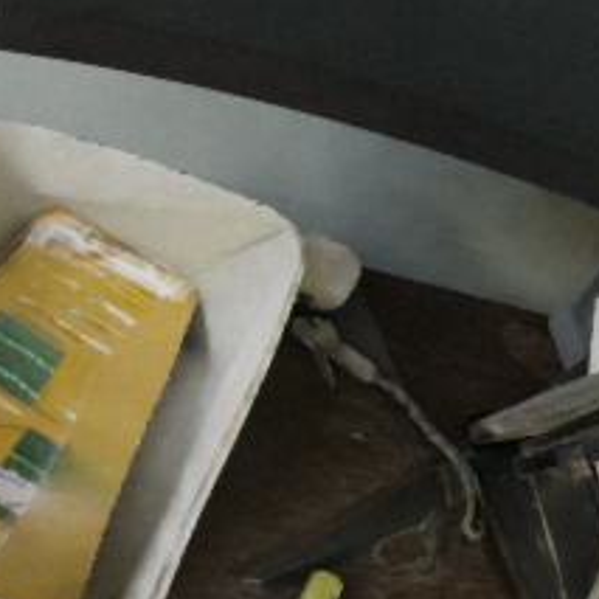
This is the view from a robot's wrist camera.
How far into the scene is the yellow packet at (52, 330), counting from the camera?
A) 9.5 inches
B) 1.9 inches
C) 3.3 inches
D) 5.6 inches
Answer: A)
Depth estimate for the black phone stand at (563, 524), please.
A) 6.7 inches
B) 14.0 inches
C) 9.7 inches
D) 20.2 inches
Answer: C)
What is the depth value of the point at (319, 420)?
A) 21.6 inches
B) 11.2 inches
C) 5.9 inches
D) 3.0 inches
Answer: B)
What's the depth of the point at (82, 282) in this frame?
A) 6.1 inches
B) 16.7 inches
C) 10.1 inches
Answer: C)
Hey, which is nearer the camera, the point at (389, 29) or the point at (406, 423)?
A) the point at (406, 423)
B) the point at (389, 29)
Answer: B)
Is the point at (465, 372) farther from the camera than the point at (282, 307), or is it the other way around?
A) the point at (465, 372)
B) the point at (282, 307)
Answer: A)
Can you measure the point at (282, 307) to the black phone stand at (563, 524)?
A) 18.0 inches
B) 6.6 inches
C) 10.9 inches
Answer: B)
